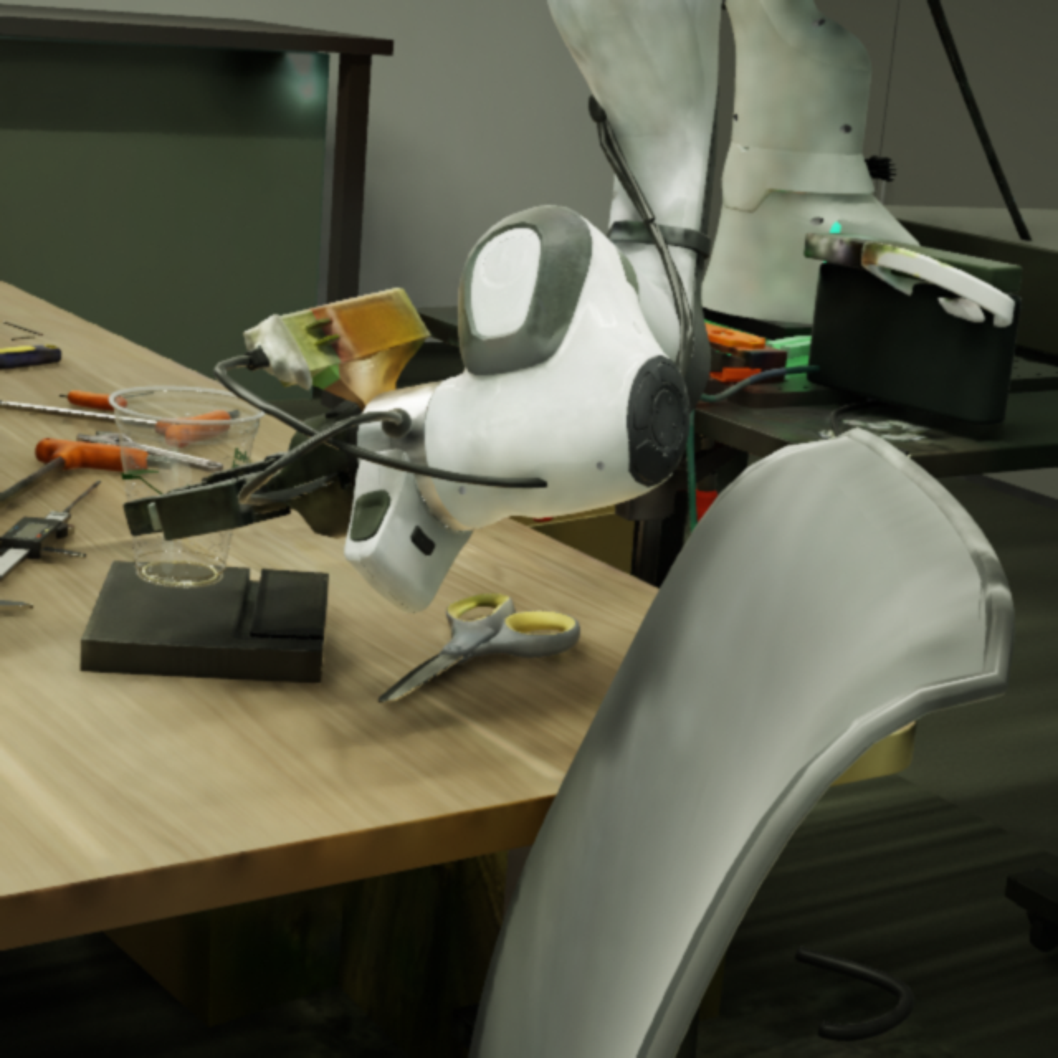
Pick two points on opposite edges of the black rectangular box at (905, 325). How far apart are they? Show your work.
Real size ≈ 12.0 cm
Opposite edges: (890, 403), (921, 246)
Size in the image = √((921 - 890)² + (403 - 246)²) = 160 px
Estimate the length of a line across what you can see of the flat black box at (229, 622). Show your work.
Real size ≈ 14.6 cm
Opposite edges: (91, 615), (325, 628)
Size in the image = √((325 - 91)² + (628 - 615)²) = 234 px
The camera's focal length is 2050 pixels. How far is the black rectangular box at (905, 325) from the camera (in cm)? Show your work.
Depth = focal length · real size / size in the image = 2050 · 12.0 / 160 = 153.8 cm
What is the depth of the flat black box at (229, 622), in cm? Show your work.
Depth = focal length · real size / size in the image = 2050 · 14.6 / 234 = 127.9 cm
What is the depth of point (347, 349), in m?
1.17
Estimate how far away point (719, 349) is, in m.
1.61
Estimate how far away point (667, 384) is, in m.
1.12
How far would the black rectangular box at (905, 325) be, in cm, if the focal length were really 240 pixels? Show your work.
Depth = focal length · real size / size in the image = 240 · 12.0 / 160 = 18.0 cm
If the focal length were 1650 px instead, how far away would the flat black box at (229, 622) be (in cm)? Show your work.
Depth = focal length · real size / size in the image = 1650 · 14.6 / 234 = 102.9 cm
